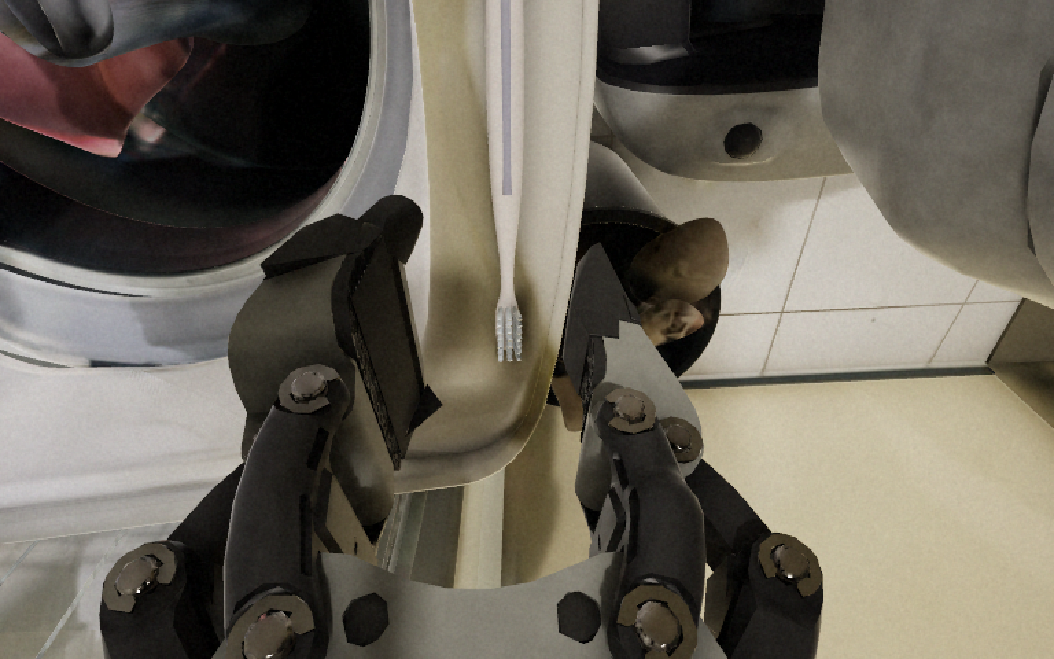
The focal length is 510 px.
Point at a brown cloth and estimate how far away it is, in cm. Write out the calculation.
Location: (664, 262)
Edge pixels: (631, 291), (727, 243)
Size in pixels = √((727 - 631)² + (291 - 243)²) = 107 px
Physical size ≈ 14.5 cm
Depth = focal length × physical size / size in pixels = 510 × 14.5 / 107 = 69.1 cm
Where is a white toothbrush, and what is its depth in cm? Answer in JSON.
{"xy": [504, 207], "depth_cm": 21.1}
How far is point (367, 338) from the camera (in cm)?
9.3
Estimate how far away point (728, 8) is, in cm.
70.6
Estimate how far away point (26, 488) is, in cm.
29.3
